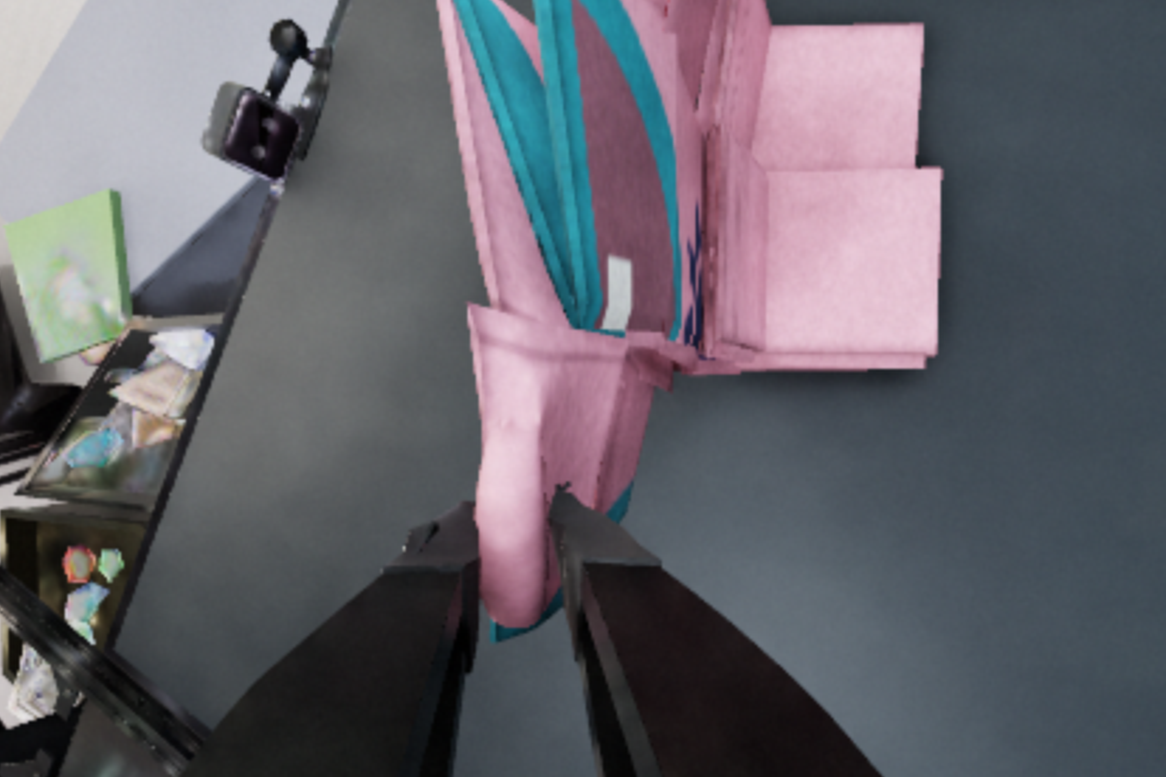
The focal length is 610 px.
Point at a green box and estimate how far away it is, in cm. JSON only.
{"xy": [69, 308], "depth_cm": 109.0}
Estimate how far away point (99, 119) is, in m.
1.08
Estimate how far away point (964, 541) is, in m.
0.29
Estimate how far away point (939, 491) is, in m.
0.29
